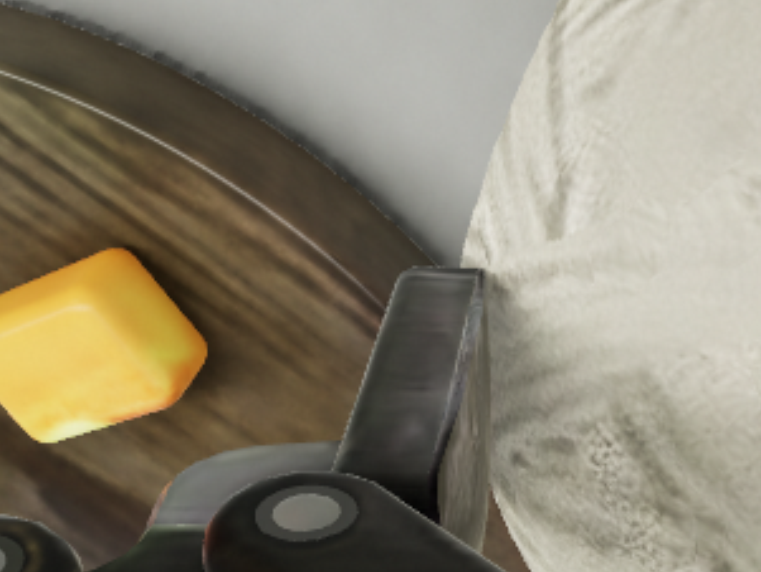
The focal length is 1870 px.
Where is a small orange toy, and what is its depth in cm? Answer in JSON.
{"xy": [135, 363], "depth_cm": 19.6}
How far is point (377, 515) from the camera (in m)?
0.11
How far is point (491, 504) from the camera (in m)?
0.21
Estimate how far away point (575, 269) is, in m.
0.14
